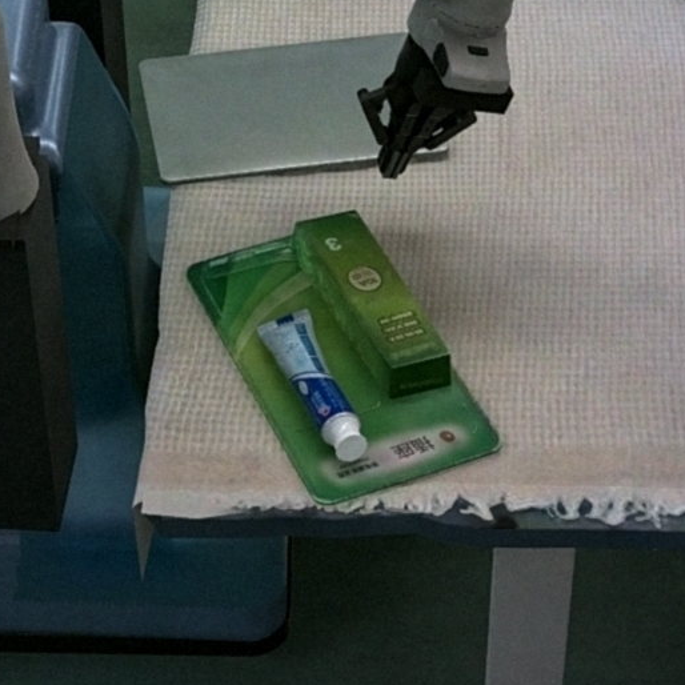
true distance the point at [380, 21] to the point at [24, 197] = 0.5 meters
range to the toothpaste tube at [325, 405] = 2.2 meters
the point at [336, 384] z distance from camera = 2.2 meters
dist the point at [551, 165] to the toothpaste tube at [325, 405] = 0.5 meters
the point at [551, 165] z-depth = 2.5 meters
the point at [148, 605] camera range = 2.8 meters
